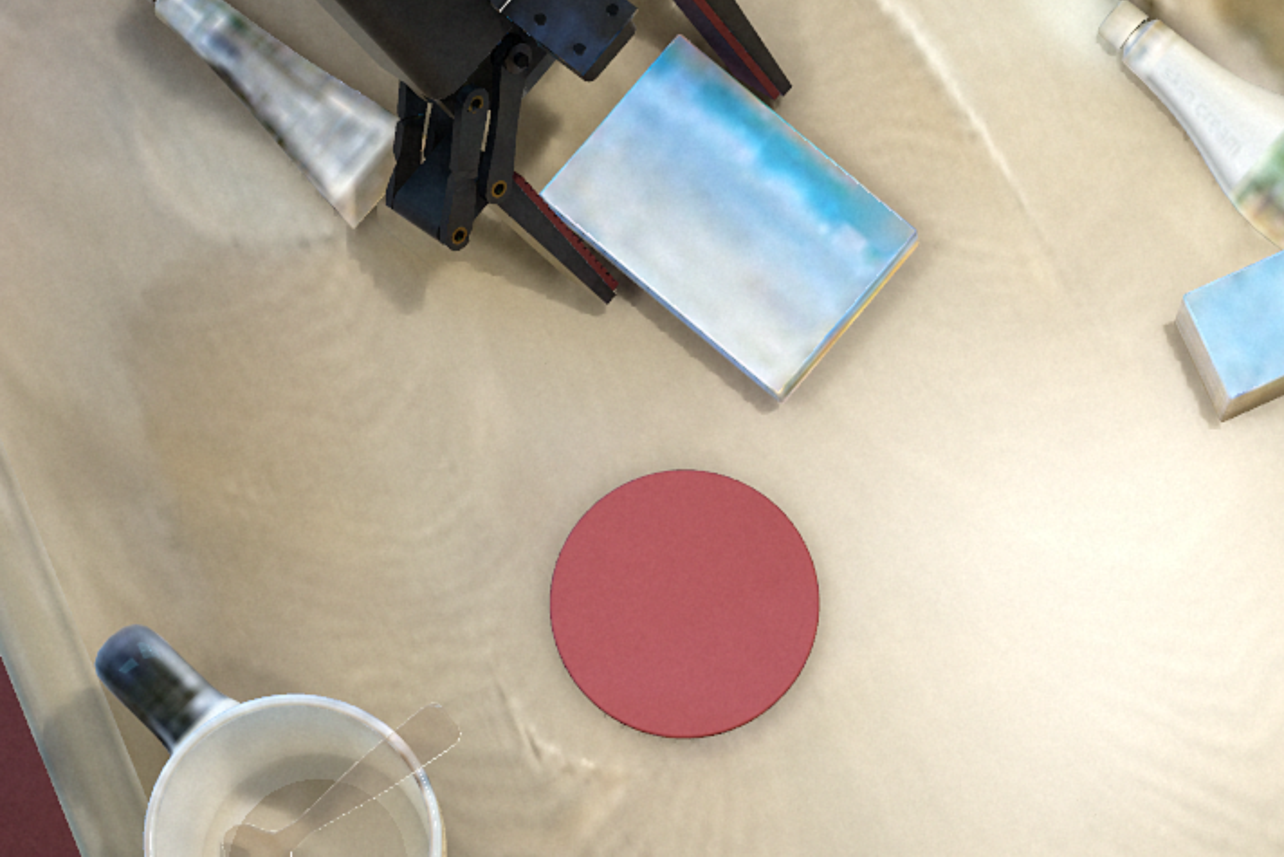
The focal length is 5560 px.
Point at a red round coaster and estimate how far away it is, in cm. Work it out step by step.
Location: (659, 592)
Edge pixels: (624, 725), (744, 483)
Span in the image = √((744 − 624)² + (725 − 483)²) = 270 px
Physical span ≈ 8.9 cm
Distance = focal length × physical span / span in the image = 5560 × 8.9 / 270 = 183.3 cm
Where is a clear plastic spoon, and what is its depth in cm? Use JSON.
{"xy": [397, 753], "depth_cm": 168.4}
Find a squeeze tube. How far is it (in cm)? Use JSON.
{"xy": [336, 156], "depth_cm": 184.4}
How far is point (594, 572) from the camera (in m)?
1.828
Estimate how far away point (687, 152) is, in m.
1.828
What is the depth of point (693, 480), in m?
1.834
